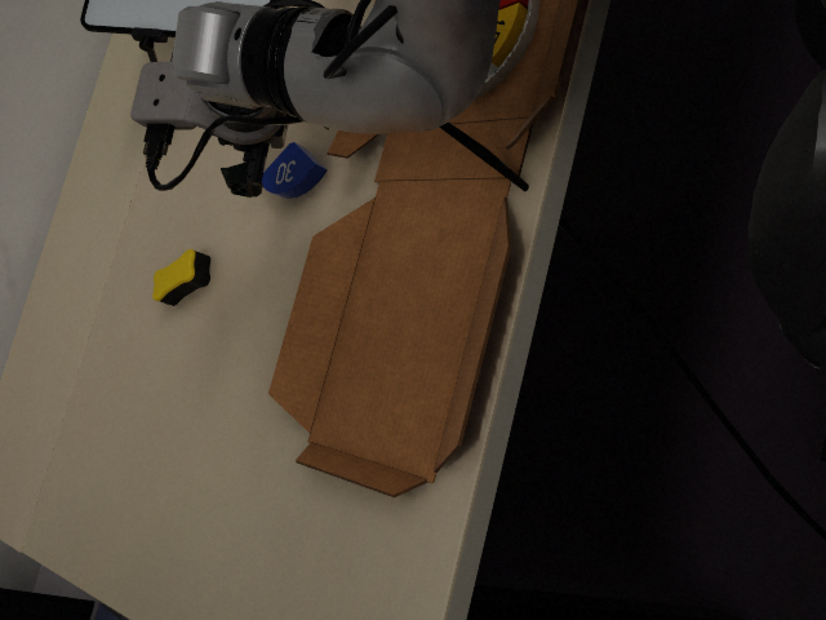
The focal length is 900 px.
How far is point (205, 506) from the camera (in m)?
0.807
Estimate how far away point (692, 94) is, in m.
1.492
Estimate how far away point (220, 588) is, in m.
0.761
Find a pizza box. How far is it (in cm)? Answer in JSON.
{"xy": [399, 386], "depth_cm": 67.4}
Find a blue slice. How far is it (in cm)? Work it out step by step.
Pixel: (292, 181)
Opposite edges: (273, 193), (312, 155)
Size in the image = sqrt((312 - 273)^2 + (193 - 155)^2) = 54 px
Physical size: about 5.3 cm
Depth = focal length * physical size / size in the image = 900 * 5.3 / 54 = 88.3 cm
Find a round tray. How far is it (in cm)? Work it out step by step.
Pixel: (493, 82)
Opposite edges: (487, 91), (539, 6)
Size in the image = sqrt((539 - 487)^2 + (91 - 6)^2) = 100 px
Physical size: about 7.3 cm
Depth = focal length * physical size / size in the image = 900 * 7.3 / 100 = 65.7 cm
